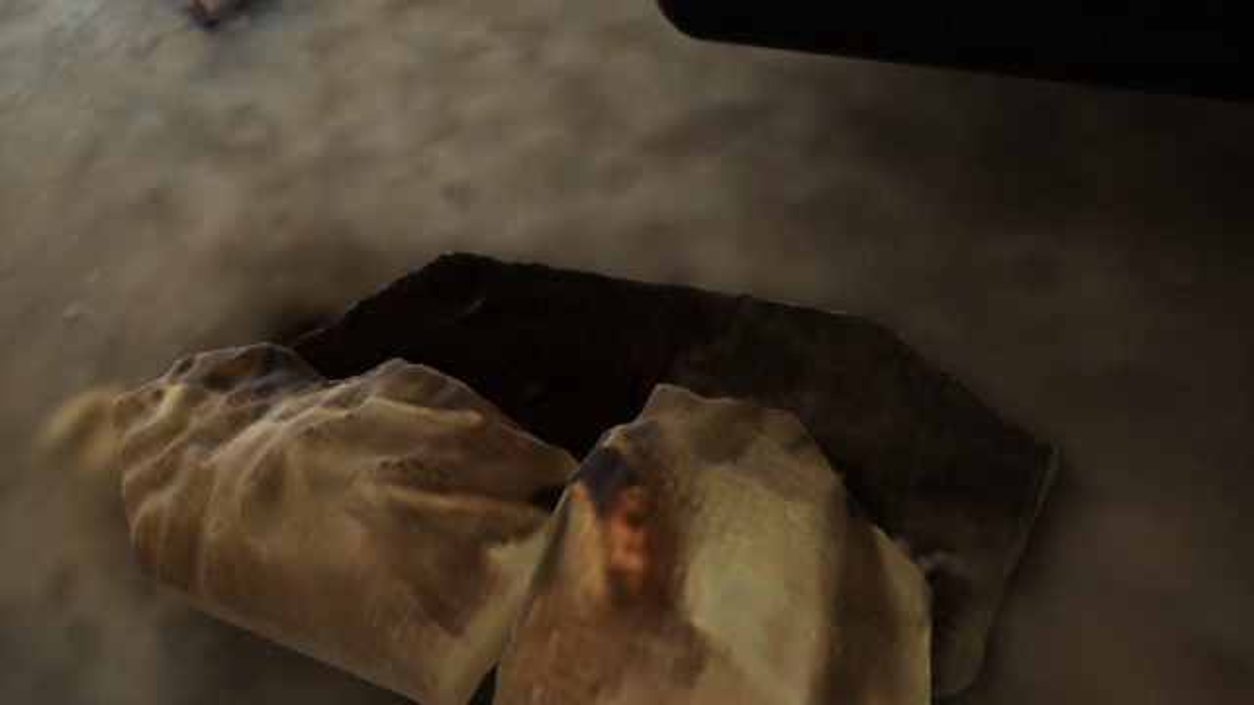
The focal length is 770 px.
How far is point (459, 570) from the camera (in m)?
0.212
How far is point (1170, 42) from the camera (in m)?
0.222
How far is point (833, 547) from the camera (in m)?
0.201
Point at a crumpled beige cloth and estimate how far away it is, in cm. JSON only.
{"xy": [645, 459], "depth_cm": 20.3}
